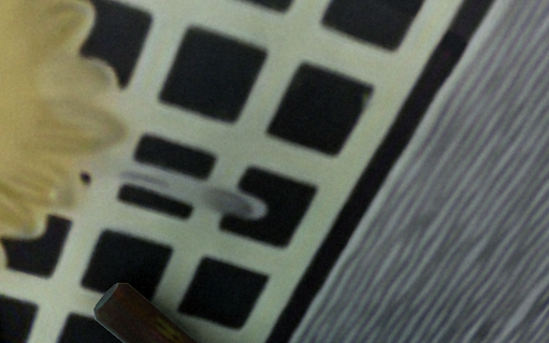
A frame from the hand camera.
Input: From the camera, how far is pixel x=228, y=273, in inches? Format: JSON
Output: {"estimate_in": 5.0}
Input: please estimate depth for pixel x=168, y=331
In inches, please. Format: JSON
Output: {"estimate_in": 4.9}
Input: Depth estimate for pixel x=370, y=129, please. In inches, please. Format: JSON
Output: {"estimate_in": 4.5}
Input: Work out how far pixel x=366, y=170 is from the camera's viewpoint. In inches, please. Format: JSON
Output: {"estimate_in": 4.6}
